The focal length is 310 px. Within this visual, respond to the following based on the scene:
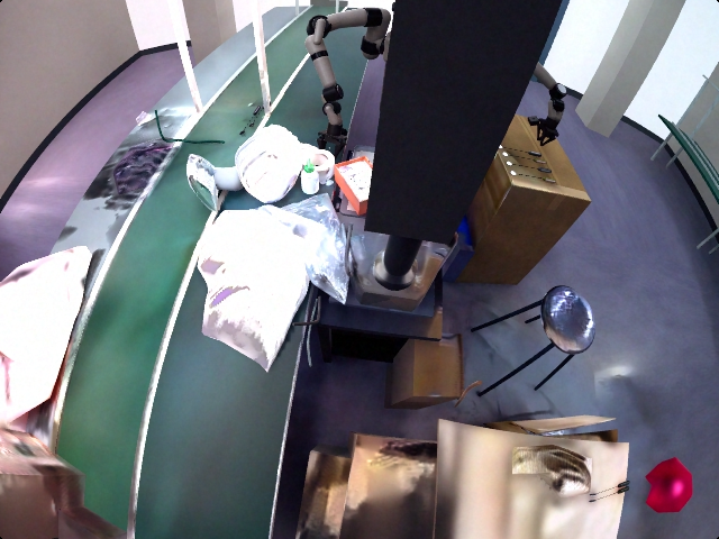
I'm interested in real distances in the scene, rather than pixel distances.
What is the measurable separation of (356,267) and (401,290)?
0.145 meters

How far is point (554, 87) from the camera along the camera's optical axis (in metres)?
0.927

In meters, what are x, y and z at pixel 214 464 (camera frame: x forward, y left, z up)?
(0.630, 0.379, -0.508)

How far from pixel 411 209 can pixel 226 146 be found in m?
1.045

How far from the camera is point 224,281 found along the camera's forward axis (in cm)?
84.7

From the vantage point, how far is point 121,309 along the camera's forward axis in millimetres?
807

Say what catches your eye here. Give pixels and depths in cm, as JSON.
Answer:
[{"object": "clear plastic bag", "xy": [328, 250], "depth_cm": 91.2}, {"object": "round stool", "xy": [566, 326], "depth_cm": 100.2}]

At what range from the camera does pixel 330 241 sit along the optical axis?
93.6 cm

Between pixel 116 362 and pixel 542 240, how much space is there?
73.21 inches

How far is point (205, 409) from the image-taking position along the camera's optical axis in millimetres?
700

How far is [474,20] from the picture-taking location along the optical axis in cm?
23.7

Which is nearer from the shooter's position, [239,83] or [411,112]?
[411,112]

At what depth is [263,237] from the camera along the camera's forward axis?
91.6 cm

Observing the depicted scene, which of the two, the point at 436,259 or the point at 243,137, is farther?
the point at 243,137

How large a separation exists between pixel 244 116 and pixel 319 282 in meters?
1.016

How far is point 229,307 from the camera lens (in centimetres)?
81.4

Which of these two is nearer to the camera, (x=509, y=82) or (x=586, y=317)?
(x=509, y=82)

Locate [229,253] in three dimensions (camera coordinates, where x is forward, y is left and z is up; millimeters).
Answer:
(874, 391, 49)
